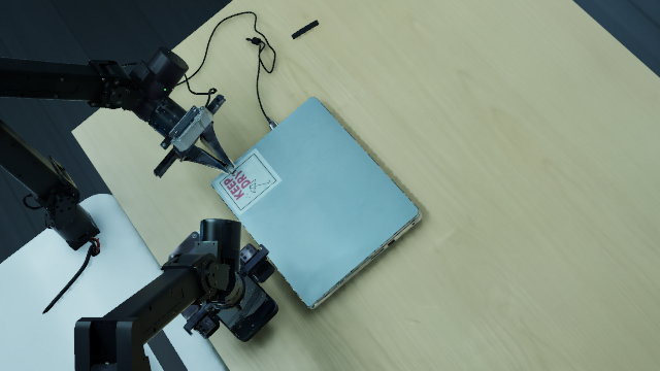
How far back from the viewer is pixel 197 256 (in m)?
2.025

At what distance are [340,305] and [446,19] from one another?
1.739 ft

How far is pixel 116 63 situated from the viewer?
7.709 feet

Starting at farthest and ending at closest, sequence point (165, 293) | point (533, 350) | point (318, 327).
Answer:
1. point (318, 327)
2. point (533, 350)
3. point (165, 293)

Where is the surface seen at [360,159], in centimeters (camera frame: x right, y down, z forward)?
(4.8, -4.2, 232.7)

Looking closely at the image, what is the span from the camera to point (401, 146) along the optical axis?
7.664 feet

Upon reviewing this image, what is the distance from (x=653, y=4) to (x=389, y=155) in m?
1.110

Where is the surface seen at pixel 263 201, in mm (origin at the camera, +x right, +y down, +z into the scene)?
(-108, 26, 2364)

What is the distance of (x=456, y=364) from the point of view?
2109 millimetres

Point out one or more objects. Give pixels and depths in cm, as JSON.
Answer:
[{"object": "laptop", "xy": [320, 193], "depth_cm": 232.6}, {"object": "black cable", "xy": [254, 41], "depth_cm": 256.2}]

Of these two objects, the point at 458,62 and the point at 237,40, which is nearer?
the point at 458,62

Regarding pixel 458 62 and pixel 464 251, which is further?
pixel 458 62

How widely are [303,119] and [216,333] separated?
38.6 cm

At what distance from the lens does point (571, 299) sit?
2087mm

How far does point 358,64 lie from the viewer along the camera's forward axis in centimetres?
245.5

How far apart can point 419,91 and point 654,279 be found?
53.3 cm

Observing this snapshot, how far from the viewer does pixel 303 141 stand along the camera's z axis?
2390mm

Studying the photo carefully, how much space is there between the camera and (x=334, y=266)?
2248 mm
